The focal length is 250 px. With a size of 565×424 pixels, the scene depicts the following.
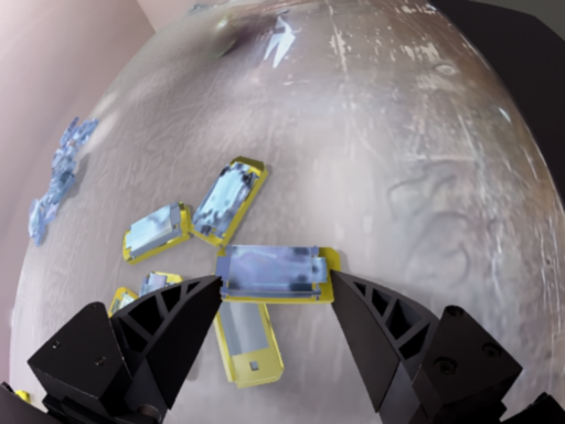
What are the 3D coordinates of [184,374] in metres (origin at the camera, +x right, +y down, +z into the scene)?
(-0.034, 0.057, 0.071)

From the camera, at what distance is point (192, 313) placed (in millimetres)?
82

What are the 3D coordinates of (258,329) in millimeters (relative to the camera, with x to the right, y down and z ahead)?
(-12, 61, 121)

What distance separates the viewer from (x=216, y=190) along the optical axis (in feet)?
0.508

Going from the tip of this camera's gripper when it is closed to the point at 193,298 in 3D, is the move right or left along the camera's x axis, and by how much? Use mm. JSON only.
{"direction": "left", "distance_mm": 29}

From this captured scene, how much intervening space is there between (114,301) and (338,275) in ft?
0.510

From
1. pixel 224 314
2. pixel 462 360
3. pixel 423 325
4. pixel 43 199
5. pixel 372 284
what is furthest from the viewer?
pixel 43 199

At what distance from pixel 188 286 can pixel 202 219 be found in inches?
2.34

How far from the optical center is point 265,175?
6.42 inches

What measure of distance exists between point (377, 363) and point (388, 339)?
11 millimetres

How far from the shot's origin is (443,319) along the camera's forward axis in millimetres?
55

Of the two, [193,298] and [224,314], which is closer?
[193,298]

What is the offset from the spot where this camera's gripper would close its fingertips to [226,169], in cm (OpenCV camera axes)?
(-3.4, -6.3, 4.1)

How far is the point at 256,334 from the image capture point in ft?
0.394

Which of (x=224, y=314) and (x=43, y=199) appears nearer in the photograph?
(x=224, y=314)

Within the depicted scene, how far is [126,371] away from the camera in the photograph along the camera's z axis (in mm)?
40

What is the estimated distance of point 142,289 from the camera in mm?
124

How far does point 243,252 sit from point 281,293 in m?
0.027

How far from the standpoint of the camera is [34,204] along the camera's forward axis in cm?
21.7

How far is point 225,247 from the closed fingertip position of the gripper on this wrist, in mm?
31

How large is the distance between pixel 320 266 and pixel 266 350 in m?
0.049

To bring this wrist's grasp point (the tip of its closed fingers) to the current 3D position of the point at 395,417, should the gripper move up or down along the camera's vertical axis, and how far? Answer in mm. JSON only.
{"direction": "down", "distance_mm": 20}

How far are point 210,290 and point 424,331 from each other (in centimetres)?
8.3

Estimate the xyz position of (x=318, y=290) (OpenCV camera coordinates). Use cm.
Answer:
(1.6, 3.6, 11.0)

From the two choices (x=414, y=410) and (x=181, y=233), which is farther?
(x=181, y=233)

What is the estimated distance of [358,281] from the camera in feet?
0.334

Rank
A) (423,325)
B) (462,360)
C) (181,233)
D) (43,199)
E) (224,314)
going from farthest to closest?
1. (43,199)
2. (181,233)
3. (224,314)
4. (423,325)
5. (462,360)
